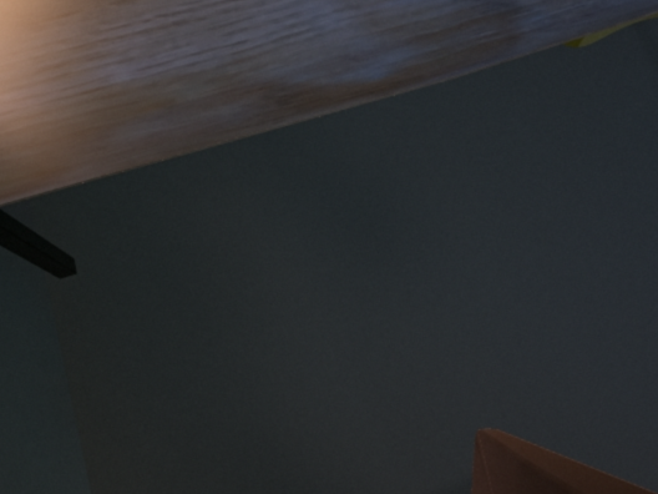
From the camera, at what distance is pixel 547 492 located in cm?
4.6

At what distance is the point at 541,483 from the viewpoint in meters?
0.047

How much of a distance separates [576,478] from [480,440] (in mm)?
23

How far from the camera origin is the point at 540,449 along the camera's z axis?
2.20 inches

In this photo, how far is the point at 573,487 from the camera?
4.2cm

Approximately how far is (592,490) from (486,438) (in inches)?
0.92

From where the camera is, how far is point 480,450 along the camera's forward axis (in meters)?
0.067

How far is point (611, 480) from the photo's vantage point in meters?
0.044

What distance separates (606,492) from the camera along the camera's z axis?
4.1 cm

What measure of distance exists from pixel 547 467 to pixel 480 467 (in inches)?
0.79

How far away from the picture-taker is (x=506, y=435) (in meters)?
0.063

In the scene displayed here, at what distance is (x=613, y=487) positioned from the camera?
0.042m

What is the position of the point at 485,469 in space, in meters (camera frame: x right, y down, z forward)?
(0.020, 0.028, 0.065)

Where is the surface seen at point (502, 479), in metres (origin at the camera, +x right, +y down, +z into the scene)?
(0.020, 0.026, 0.058)

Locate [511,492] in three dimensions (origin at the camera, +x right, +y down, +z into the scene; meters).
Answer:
(0.020, 0.026, 0.055)
